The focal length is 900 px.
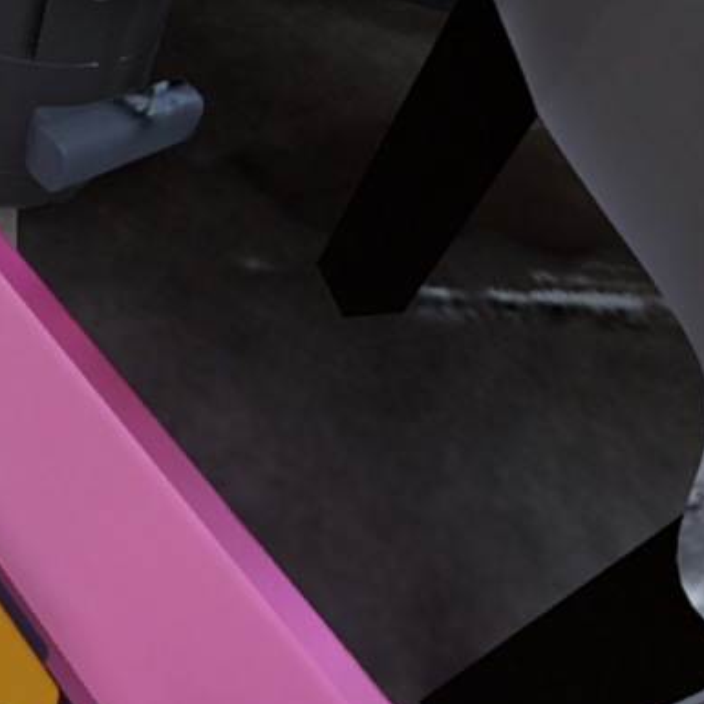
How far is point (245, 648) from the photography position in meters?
0.20

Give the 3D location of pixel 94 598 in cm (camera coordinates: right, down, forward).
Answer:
(-7.0, 6.7, 23.8)

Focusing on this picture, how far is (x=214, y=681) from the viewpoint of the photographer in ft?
0.70

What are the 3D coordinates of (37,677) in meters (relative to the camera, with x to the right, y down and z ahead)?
(-0.080, 0.083, 0.220)

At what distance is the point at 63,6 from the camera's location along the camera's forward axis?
29.7 cm

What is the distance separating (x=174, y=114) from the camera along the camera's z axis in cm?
35.5

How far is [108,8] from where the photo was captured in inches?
12.15

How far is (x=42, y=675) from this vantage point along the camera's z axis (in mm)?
221

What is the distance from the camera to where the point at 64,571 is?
0.24 metres

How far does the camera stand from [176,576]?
0.21 m

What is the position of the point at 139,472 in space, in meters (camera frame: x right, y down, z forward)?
(-0.049, 0.028, 0.201)

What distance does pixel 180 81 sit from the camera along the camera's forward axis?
36.5 centimetres
